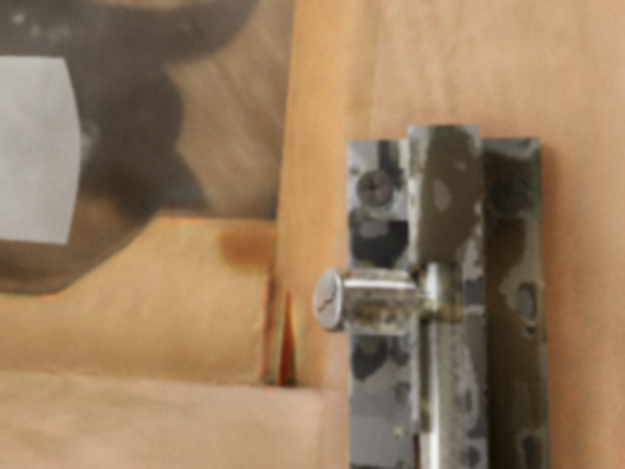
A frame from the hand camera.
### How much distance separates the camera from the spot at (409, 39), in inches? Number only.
9.3

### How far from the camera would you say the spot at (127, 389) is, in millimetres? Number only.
232

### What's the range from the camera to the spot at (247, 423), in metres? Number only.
0.229

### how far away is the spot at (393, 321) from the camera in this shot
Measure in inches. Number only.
8.4

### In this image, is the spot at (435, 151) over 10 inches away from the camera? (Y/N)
N.

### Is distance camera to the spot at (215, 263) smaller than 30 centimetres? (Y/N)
Y.

